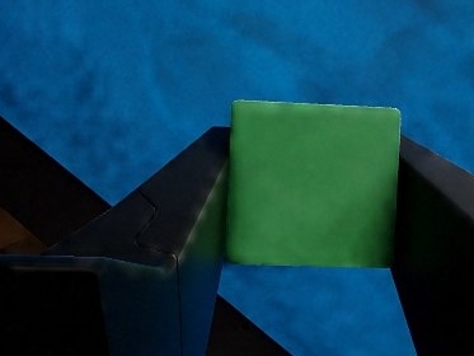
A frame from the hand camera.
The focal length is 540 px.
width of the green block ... 2.9 cm
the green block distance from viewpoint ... 9.1 cm
